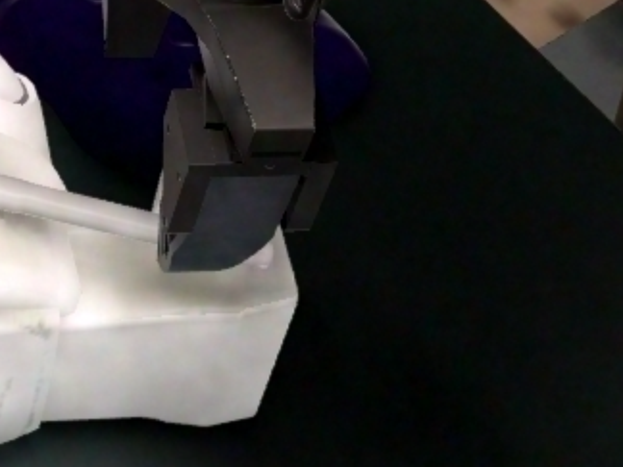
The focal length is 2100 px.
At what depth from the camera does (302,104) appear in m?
0.516

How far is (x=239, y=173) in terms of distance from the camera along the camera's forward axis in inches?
20.86

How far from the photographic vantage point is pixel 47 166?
2.295 feet

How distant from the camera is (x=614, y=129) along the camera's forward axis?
810mm

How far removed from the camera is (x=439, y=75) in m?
0.821

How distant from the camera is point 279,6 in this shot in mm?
528

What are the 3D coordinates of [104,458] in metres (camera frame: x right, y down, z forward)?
(-0.072, 0.079, 0.731)

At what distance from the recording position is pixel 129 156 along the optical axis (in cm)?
78.7

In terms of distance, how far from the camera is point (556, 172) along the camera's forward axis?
79.9 centimetres

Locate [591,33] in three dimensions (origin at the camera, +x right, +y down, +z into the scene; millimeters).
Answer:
(221, -159, 1711)

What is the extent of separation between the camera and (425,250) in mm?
780
